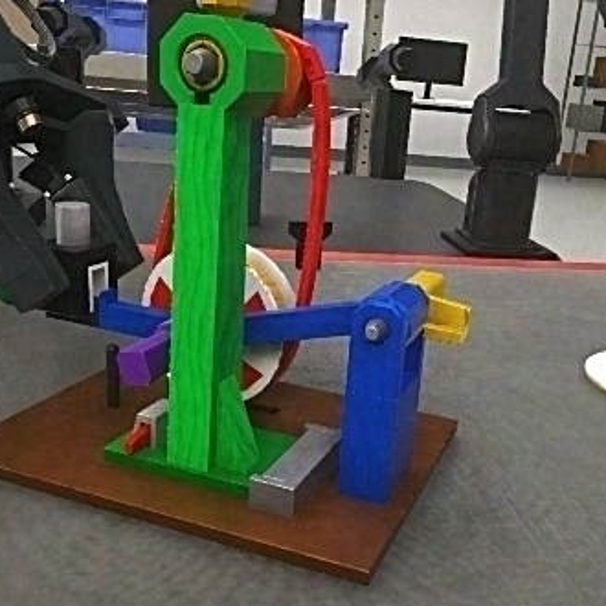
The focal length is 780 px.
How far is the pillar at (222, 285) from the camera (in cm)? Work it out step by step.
True size ~ 17.0 cm
Opposite edges: (195, 484), (259, 24)
Size in the image = sqrt((259 - 195)**2 + (484 - 24)**2) = 464 px
Distance = focal length * true size / size in the image = 780 * 17.0 / 464 = 28.6 cm
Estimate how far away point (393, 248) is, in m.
0.901
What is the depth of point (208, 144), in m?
0.266
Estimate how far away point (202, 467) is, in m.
0.299
